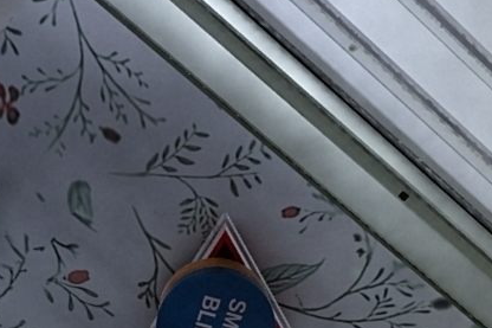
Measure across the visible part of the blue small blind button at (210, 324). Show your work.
Actual size ≈ 4.8 cm
Edges: (156, 324), (275, 324)
Apparent size = 275 - 156 = 119 px
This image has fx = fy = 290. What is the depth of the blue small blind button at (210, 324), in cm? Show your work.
Depth = focal length · actual size / apparent size = 290 · 4.8 / 119 = 11.7 cm
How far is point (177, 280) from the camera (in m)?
0.120
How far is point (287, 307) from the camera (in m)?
0.138
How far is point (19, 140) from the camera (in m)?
0.128
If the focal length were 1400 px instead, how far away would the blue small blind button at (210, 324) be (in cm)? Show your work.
Depth = focal length · actual size / apparent size = 1400 · 4.8 / 119 = 56.5 cm
